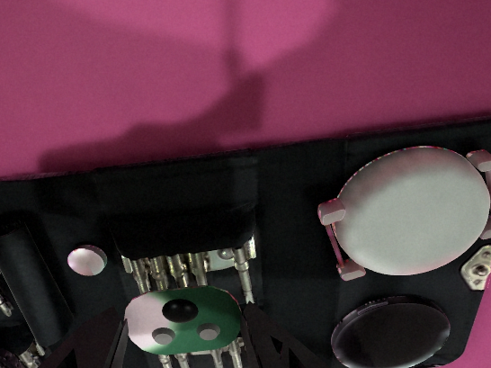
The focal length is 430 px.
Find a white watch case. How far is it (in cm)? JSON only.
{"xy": [427, 227], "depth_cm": 11.9}
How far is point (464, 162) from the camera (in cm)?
11.3
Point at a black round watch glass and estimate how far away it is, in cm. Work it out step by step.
Pixel: (364, 330)
Edges: (331, 349), (448, 319)
Size in pixels = sqrt((448 - 331)**2 + (349 - 319)**2) = 121 px
Actual size ~ 4.0 cm
Distance from the camera = focal length * actual size / size in pixels = 430 * 4.0 / 121 = 14.2 cm
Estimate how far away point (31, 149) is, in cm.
12.1
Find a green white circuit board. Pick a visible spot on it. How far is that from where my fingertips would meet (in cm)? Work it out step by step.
Where the fingertips would meet: pixel (183, 319), depth ~ 11.7 cm
Green white circuit board: pixel (199, 318), depth ~ 11.6 cm
Ahead = object depth - fingertip depth = 11.6 - 11.7 = -0.1 cm
Right of the fingertips ~ 0.4 cm
Down from the fingertips ~ -0.1 cm
Straight-line distance = sqrt(ahead**2 + right**2 + down**2) = sqrt((-0.1)**2 + 0.4**2 + (-0.1)**2) = 0.4 cm
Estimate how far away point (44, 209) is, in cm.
12.8
